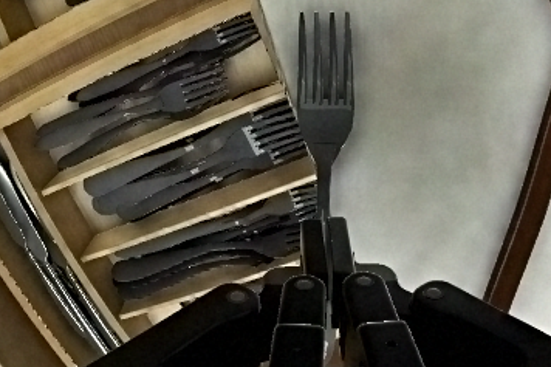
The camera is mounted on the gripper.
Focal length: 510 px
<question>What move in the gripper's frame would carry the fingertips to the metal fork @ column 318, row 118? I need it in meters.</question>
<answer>left by 0.001 m, up by 0.035 m, forward by 0.034 m</answer>
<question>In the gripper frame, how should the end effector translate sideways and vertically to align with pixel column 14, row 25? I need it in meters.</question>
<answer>left by 0.226 m, up by 0.060 m</answer>
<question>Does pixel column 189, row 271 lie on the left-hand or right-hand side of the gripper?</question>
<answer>left</answer>
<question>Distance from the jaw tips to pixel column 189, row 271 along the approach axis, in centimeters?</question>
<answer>19.9 cm</answer>
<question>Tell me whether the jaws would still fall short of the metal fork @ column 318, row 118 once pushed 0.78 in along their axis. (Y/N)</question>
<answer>Y</answer>
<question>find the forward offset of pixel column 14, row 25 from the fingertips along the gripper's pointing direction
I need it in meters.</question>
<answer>0.201 m</answer>
